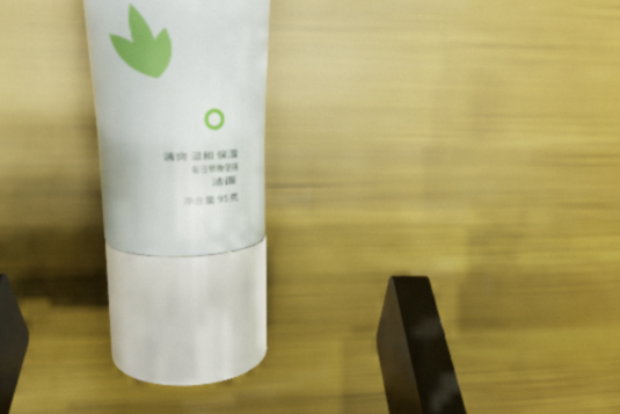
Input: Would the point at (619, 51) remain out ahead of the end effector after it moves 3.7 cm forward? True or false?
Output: true
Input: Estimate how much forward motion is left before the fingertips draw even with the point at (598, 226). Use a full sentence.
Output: Looking down the gripper's axis, the fingertips are behind the point at (598, 226) by 6.6 cm.
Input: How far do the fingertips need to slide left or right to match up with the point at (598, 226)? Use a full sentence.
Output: Taken left-right from the claw, the point at (598, 226) is located 12.9 cm right.
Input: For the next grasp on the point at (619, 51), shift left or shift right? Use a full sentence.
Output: To grasp the point at (619, 51), the jaws have to slide right.
